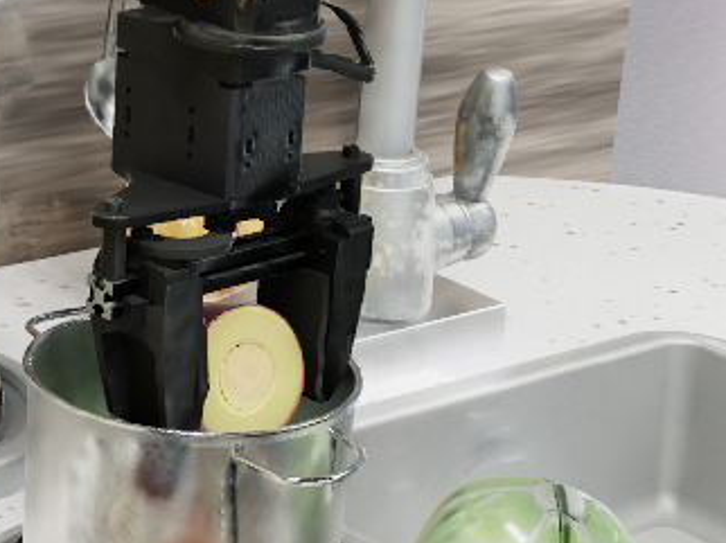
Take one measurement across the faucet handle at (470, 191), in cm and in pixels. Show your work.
Physical span ~ 7.2 cm
Opposite edges: (458, 261), (492, 65)
Apparent span = sqrt((492 - 458)**2 + (261 - 65)**2) = 199 px
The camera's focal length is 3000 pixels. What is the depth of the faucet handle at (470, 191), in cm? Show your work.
Distance = focal length * physical span / apparent span = 3000 * 7.2 / 199 = 108.5 cm
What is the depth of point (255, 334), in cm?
81.8
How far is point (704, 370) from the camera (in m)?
1.116
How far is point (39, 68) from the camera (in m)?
1.104
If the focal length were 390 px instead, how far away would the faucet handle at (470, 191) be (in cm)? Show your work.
Distance = focal length * physical span / apparent span = 390 * 7.2 / 199 = 14.1 cm
